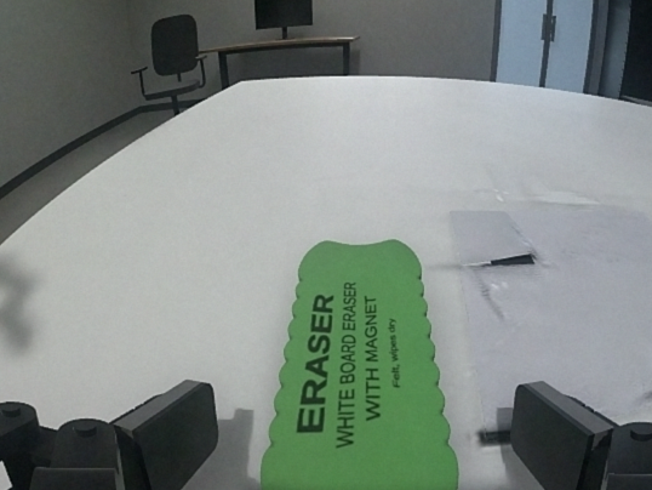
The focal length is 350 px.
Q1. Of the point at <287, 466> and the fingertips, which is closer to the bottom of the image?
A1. the point at <287, 466>

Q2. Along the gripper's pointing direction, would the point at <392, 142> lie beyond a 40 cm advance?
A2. nope

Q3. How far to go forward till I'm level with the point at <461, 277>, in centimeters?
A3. ~7.6 cm

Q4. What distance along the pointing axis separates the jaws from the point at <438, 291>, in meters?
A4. ~0.068 m

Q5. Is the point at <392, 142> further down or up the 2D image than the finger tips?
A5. up

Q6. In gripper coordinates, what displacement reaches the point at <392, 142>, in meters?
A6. right: 0.025 m; up: 0.159 m; forward: 0.229 m

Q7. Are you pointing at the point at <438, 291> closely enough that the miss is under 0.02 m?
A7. nope

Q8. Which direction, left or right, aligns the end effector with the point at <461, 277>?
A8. right

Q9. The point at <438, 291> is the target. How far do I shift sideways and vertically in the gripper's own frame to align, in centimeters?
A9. right: 3.4 cm; up: 3.0 cm

